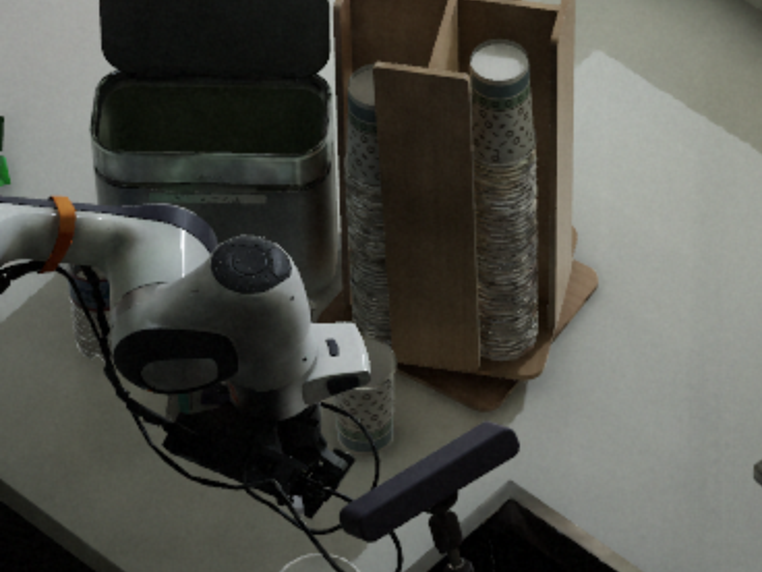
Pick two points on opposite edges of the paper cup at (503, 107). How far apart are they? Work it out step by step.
True size ≈ 12.9 cm
Edges: (500, 39), (506, 165)
Size in pixels = √((506 − 500)² + (165 − 39)²) = 126 px
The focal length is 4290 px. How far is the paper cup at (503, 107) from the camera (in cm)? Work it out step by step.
Depth = focal length × true size / size in pixels = 4290 × 12.9 / 126 = 439.2 cm
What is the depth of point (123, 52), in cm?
444.8
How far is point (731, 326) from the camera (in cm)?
454.3
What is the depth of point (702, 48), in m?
4.83
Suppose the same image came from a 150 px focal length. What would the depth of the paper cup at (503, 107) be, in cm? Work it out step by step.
Depth = focal length × true size / size in pixels = 150 × 12.9 / 126 = 15.4 cm
